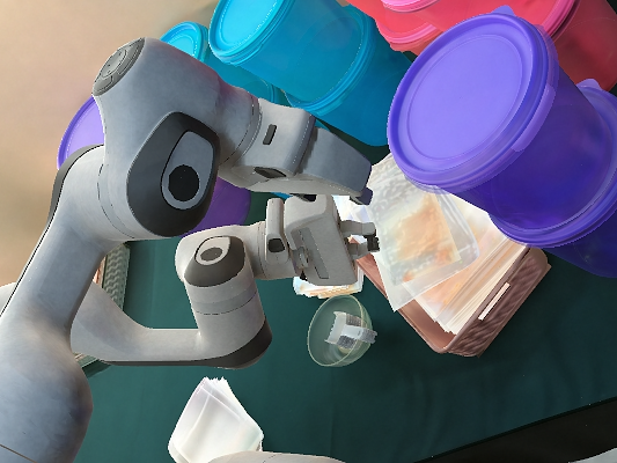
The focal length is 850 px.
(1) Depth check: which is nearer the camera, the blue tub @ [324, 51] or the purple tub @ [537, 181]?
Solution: purple tub
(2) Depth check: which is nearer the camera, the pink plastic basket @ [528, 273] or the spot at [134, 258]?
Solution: pink plastic basket @ [528, 273]
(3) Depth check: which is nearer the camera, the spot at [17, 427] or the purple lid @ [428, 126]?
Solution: spot at [17, 427]
